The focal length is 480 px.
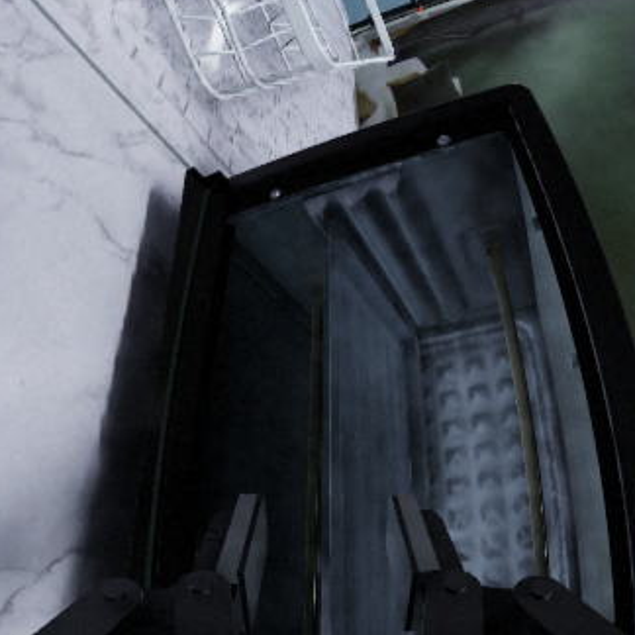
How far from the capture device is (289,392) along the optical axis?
0.910 feet

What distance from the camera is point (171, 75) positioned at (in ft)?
0.876

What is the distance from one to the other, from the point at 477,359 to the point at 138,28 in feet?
1.055

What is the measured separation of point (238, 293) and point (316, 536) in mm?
132

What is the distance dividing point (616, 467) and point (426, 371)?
0.236 m

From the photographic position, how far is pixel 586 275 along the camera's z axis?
13.2 centimetres

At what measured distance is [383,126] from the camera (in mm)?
207

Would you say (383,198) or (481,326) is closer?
(383,198)

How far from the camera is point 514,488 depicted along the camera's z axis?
278 mm

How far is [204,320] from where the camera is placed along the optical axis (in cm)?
20.2

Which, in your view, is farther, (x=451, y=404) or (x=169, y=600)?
(x=451, y=404)

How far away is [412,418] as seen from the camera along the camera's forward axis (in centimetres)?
30.8

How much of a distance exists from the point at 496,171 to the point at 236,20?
0.995 ft

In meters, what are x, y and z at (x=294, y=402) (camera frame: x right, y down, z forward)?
(-0.013, 0.051, 0.281)

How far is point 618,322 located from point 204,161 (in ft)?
0.831

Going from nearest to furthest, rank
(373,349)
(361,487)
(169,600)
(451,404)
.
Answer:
(169,600), (361,487), (373,349), (451,404)

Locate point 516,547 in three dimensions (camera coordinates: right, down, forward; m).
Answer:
(0.124, 0.148, 0.260)

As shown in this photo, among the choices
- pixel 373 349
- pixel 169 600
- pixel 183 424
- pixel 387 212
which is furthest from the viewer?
pixel 373 349

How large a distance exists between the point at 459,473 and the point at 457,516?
30 mm

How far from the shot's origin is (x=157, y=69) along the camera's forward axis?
0.255 metres

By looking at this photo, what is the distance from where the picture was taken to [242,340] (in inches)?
9.58

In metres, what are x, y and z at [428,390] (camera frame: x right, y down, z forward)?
(0.081, 0.054, 0.339)

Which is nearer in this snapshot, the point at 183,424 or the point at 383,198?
the point at 183,424
